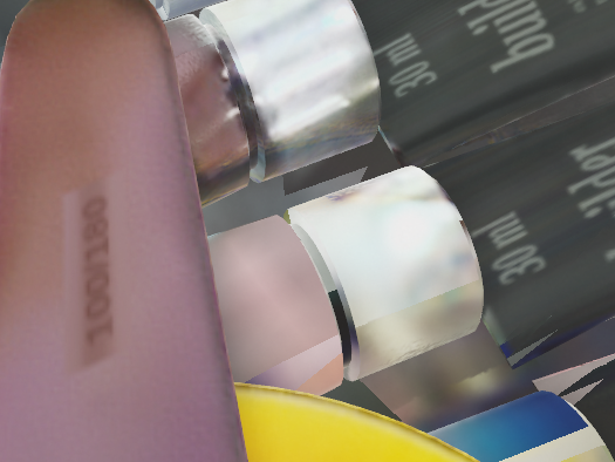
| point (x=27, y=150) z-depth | 5in |
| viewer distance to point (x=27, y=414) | 5in |
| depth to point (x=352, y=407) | 5in |
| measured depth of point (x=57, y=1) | 6in |
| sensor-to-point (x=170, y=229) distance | 5in |
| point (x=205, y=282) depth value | 5in |
